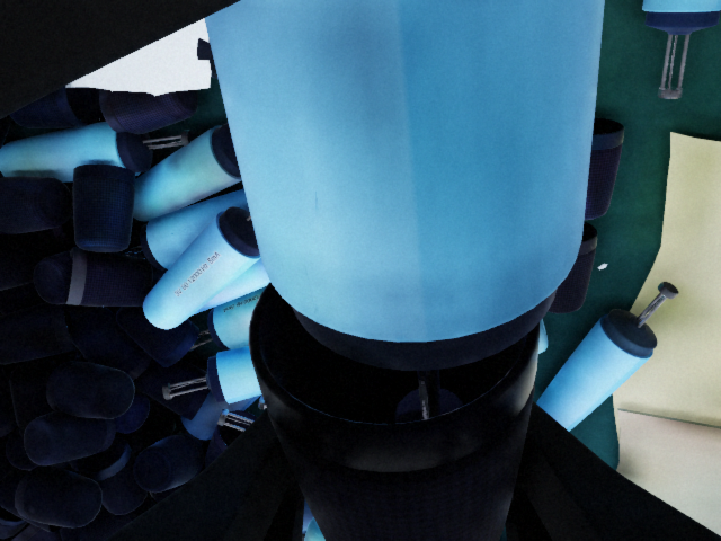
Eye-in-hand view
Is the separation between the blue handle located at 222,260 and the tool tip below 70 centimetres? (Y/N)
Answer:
Y.
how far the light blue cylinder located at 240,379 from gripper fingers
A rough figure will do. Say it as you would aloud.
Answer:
Thirty-four centimetres.
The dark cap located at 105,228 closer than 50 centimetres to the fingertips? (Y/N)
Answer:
Y.
